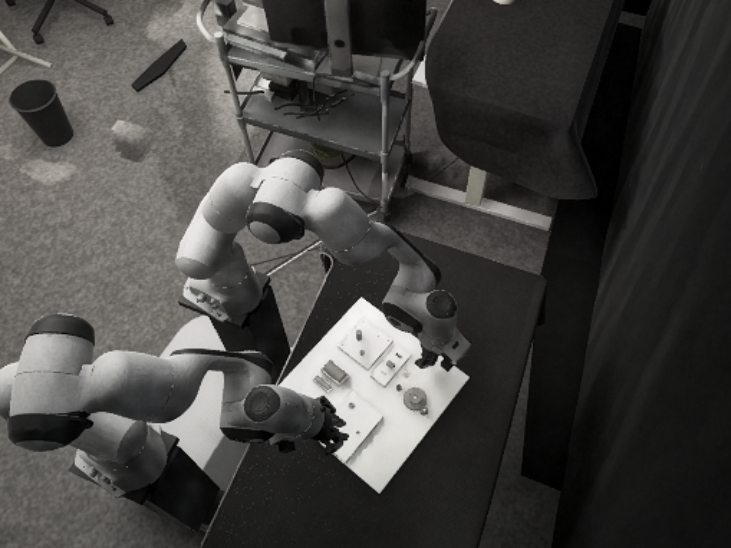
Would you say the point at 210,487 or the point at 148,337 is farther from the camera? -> point at 148,337
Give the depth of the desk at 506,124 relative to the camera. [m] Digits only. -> 2.34
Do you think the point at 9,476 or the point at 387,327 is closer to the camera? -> point at 387,327
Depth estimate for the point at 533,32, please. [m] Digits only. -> 2.51
